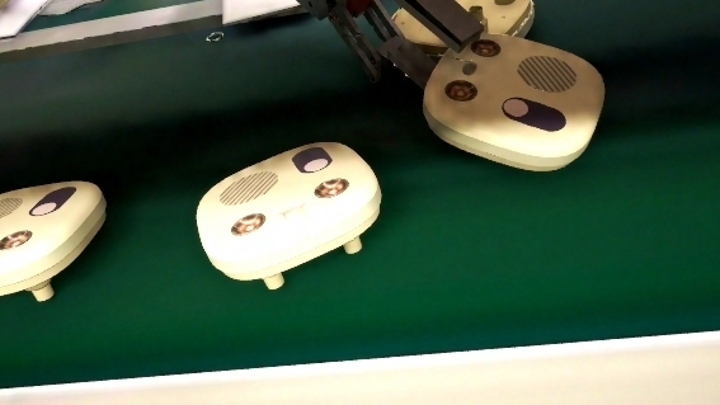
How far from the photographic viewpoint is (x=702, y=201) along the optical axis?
0.339m

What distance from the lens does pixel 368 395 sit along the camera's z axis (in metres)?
0.287

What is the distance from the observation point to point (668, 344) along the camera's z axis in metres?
0.274

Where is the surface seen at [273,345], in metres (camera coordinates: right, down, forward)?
(-0.046, 0.076, 0.329)

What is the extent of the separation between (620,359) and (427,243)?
0.123m

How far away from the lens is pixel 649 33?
46.3 centimetres

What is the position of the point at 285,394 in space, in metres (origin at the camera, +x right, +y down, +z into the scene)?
(-0.036, 0.091, 0.296)

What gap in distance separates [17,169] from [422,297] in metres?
0.363

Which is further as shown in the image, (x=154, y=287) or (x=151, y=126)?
(x=151, y=126)

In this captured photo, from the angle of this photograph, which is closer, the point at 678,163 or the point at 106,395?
the point at 106,395

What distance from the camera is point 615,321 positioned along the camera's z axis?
0.976 feet

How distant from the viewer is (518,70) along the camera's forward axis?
1.305 feet

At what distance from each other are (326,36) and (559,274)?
33.0 centimetres

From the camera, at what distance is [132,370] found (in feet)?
1.104

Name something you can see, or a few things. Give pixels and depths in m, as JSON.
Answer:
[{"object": "cream rounded-square casing", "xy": [550, 112], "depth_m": 0.373}]

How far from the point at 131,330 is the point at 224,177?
0.130m

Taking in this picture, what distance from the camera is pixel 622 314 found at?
0.983 feet

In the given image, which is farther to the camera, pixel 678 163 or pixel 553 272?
pixel 678 163
